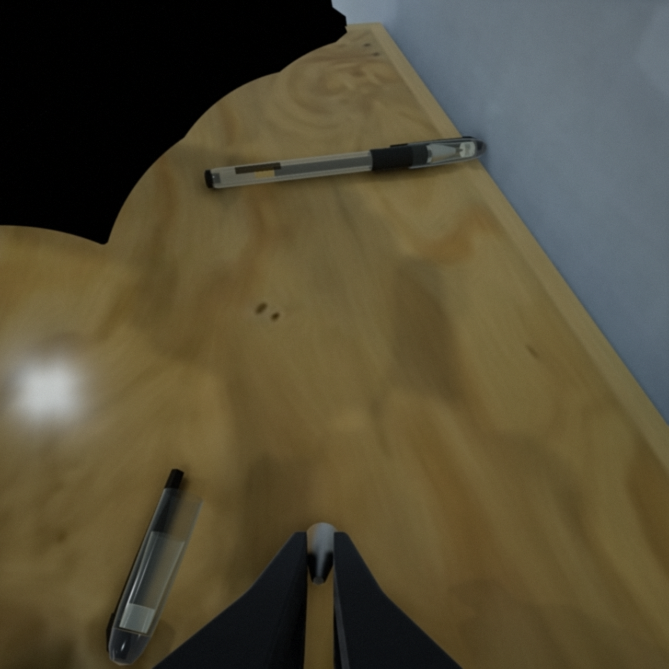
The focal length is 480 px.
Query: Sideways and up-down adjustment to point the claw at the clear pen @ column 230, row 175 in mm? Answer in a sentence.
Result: Lining the jaws up with the clear pen @ column 230, row 175 requires a translation of 48 mm to the left and 94 mm up.
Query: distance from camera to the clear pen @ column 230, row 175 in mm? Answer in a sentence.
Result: The clear pen @ column 230, row 175 lies at roughly 236 mm from the camera.
